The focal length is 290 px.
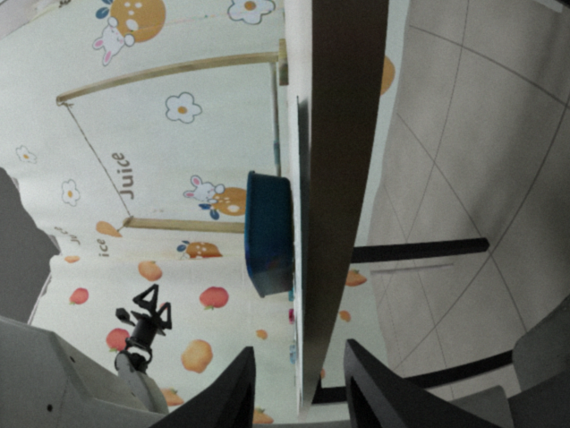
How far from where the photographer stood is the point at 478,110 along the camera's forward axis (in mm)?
889

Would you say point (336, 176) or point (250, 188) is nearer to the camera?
point (336, 176)

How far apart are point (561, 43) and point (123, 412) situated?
3.606 feet

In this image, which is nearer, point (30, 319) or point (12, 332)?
point (12, 332)

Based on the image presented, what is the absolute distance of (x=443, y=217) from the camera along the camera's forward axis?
1.247m

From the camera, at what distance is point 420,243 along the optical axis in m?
0.906

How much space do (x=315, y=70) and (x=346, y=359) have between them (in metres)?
0.097

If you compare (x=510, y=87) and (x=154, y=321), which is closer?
(x=154, y=321)

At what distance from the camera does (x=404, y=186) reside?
1.722 m

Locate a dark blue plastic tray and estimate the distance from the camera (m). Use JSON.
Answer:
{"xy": [264, 259], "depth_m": 0.373}

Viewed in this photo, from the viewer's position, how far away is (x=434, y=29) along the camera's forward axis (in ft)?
3.537

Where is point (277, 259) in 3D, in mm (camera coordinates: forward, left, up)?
(377, 9, -60)

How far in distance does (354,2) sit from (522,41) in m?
1.011

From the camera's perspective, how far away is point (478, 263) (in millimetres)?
954

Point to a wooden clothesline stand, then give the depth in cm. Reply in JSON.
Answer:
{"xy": [283, 69], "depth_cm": 34.5}

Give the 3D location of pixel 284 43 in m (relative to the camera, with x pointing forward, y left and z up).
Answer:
(0.443, 0.002, 0.298)

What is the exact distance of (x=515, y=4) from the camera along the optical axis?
528 millimetres

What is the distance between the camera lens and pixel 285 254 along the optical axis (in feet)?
1.235

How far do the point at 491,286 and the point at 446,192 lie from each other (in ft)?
1.666
